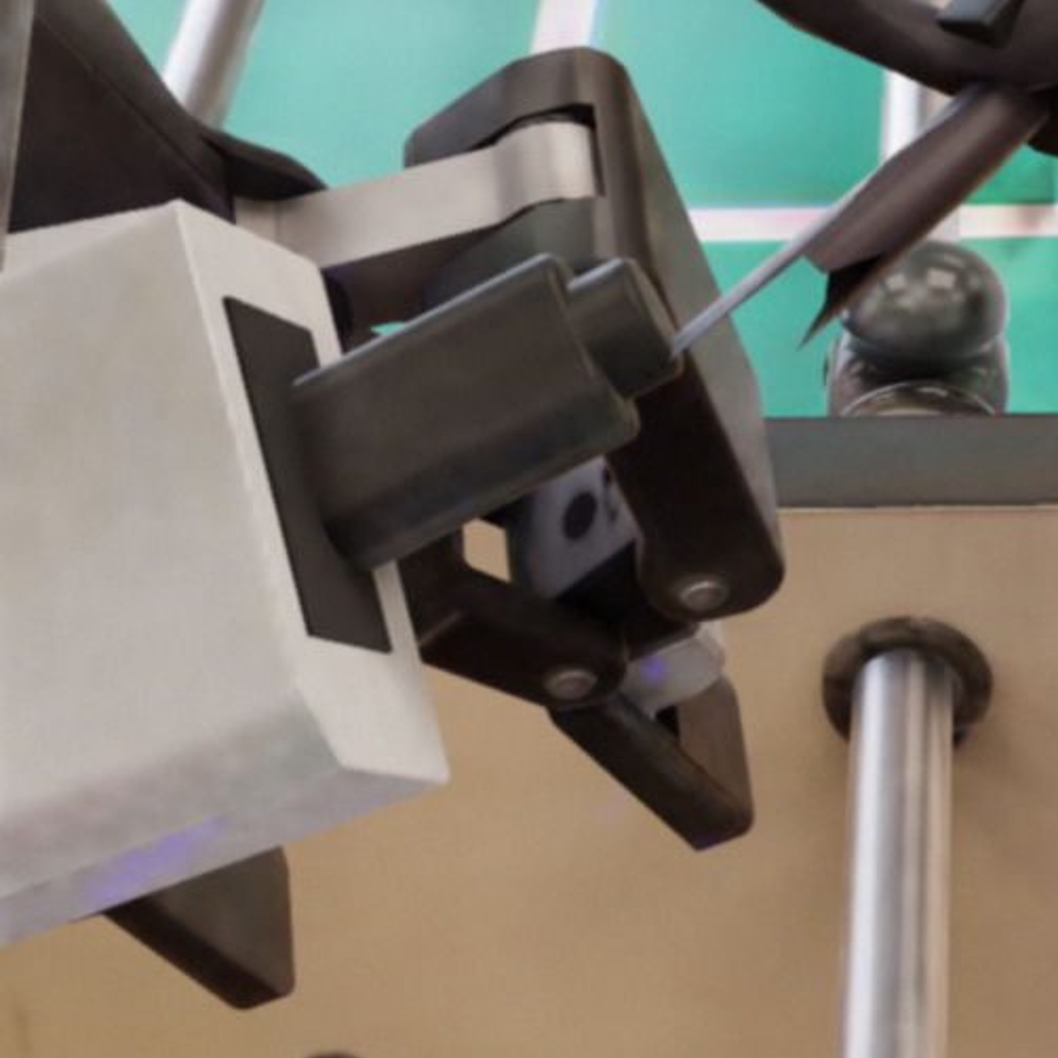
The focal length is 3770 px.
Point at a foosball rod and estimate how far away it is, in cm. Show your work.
Pixel: (911, 770)
Opposite edges: (841, 930), (948, 935)
Apparent span = sqrt((948 - 841)^2 + (935 - 930)^2) = 107 px
Actual span: about 1.6 cm
Distance = focal length * actual span / apparent span = 3770 * 1.6 / 107 = 56.4 cm
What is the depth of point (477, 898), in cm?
62.8
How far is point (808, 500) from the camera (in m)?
0.580
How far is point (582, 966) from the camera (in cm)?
63.6
